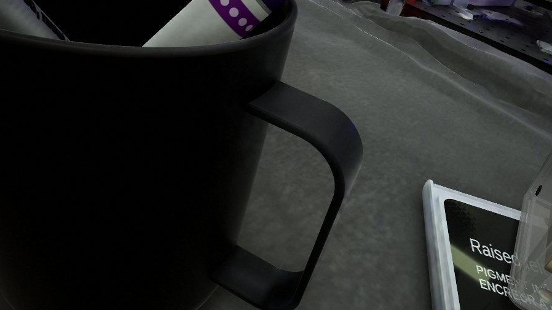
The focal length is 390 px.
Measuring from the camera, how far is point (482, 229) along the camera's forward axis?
17.6 cm

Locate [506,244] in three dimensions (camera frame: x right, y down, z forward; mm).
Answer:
(104, 40, 172)

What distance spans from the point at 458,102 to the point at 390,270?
0.685ft

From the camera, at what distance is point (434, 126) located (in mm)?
280

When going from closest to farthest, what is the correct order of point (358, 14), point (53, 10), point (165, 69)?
point (165, 69)
point (53, 10)
point (358, 14)

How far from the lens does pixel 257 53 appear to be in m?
0.07

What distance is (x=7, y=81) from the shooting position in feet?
0.19

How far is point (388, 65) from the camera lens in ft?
1.18

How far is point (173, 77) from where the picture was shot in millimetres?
63

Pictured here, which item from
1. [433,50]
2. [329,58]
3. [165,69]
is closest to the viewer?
[165,69]

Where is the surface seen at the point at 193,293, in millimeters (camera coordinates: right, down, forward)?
(-25, 41, 117)

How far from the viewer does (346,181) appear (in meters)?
0.08

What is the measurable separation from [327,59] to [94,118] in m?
0.29

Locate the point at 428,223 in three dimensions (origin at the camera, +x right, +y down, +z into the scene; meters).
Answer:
(0.074, 0.033, 0.186)

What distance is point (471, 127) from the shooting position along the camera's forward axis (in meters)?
0.29

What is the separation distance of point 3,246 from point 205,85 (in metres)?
0.06

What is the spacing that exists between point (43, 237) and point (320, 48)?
309mm

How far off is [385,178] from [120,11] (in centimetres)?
16.0

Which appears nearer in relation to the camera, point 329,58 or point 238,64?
point 238,64

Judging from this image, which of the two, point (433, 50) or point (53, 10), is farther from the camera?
point (433, 50)

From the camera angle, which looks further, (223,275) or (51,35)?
(223,275)

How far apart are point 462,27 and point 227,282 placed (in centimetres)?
46.2

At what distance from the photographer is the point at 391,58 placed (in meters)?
0.36
